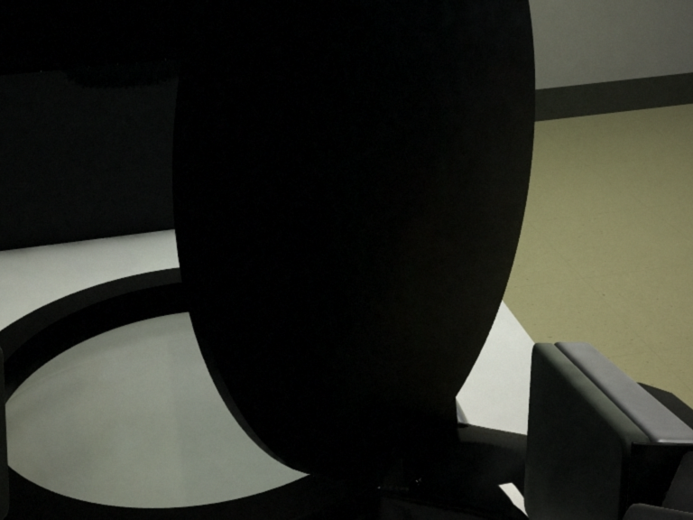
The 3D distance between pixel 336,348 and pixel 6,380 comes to 12 cm.
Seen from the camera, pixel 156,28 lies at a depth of 82 cm.
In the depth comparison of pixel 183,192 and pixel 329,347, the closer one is pixel 183,192.
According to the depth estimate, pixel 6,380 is 25 cm from the camera.
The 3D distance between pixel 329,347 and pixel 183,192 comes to 4 cm.
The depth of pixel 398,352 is 19 cm.
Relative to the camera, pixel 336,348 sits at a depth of 17 cm.
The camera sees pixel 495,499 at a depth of 19 cm.
